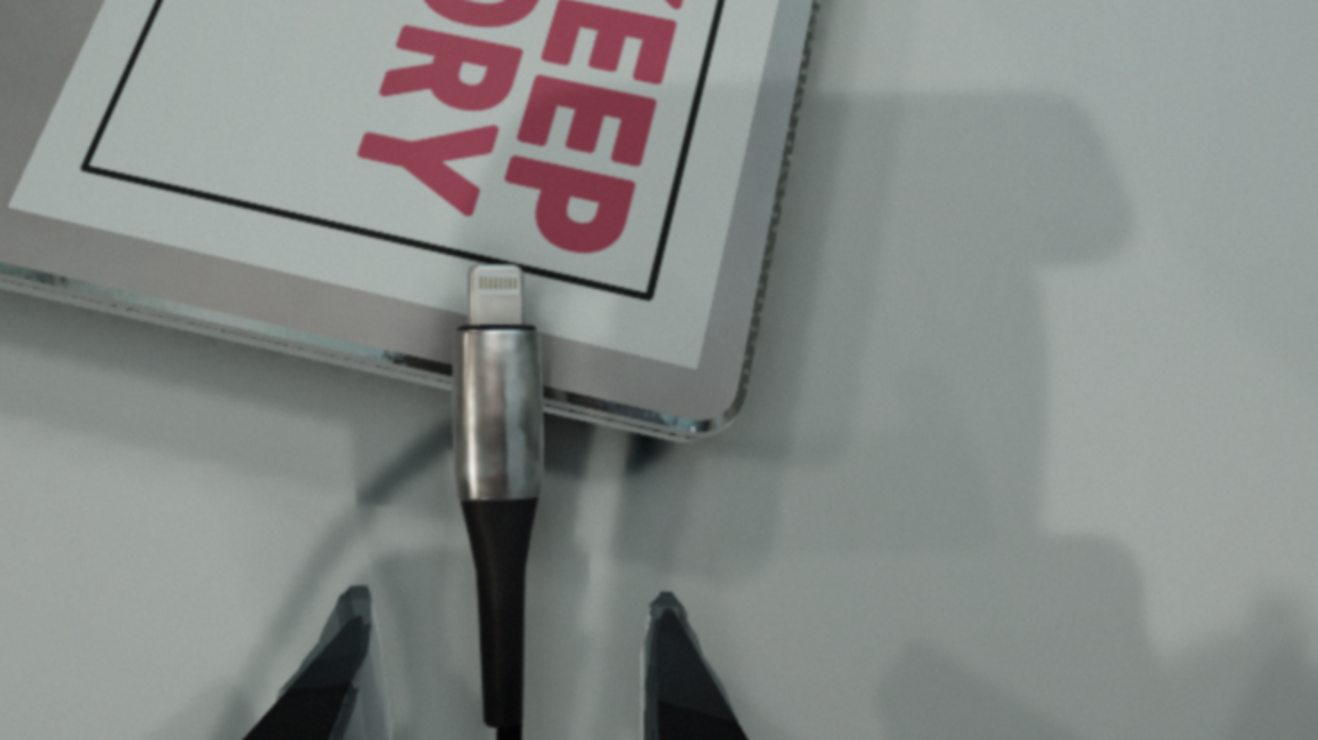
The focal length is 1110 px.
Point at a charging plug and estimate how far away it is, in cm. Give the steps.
Location: (500, 419)
Edge pixels: (497, 264), (497, 727)
Span in pixels = 727 − 264 = 463 px
Real span ≈ 5.1 cm
Depth = focal length × real span ÷ span in pixels = 1110 × 5.1 ÷ 463 = 12.2 cm
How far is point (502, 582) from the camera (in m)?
0.122
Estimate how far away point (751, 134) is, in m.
0.142
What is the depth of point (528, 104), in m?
0.144
